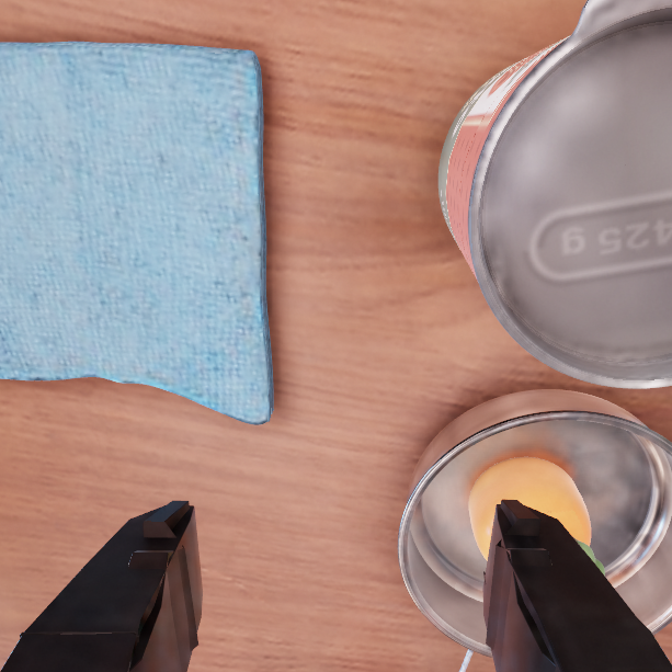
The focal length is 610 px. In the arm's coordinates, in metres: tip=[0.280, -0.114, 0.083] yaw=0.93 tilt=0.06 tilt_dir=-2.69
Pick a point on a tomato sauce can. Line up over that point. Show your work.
Tomato sauce can: at (463, 129)
Going straight down, the gripper lands at: (364, 365)
Error right in the image ≈ 0.024 m
Error up in the image ≈ 0.074 m
Image right, in the arm's axes = (cos(yaw), sin(yaw)) = (cos(0.93), sin(0.93)) = (0.598, 0.802)
Image up, in the arm's axes = (-sin(yaw), cos(yaw)) = (-0.802, 0.598)
Move = error right * image right + error up * image up = 0.024 * (0.598, 0.802) + 0.074 * (-0.802, 0.598) = (-0.045, 0.064) m
Target = tip + move = (0.280, -0.114) + (-0.045, 0.064) = (0.235, -0.050) m
Distance to move = sqrt((-0.045)^2 + 0.064^2) = 0.078 m
Lined up before moving (within 0.02 m)? 0.078 >= 0.02, so no
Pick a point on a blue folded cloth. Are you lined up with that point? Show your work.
Blue folded cloth: at (98, 258)
Going straight down, the gripper lands at: (364, 365)
Error right in the image ≈ -0.082 m
Error up in the image ≈ 0.038 m
Image right, in the arm's axes = (cos(yaw), sin(yaw)) = (cos(0.93), sin(0.93)) = (0.598, 0.802)
Image up, in the arm's axes = (-sin(yaw), cos(yaw)) = (-0.802, 0.598)
Move = error right * image right + error up * image up = -0.082 * (0.598, 0.802) + 0.038 * (-0.802, 0.598) = (-0.080, -0.043) m
Target = tip + move = (0.280, -0.114) + (-0.080, -0.043) = (0.200, -0.157) m
Distance to move = sqrt((-0.080)^2 + (-0.043)^2) = 0.091 m
Lined up (within 0.02 m)? 0.091 >= 0.02, so no
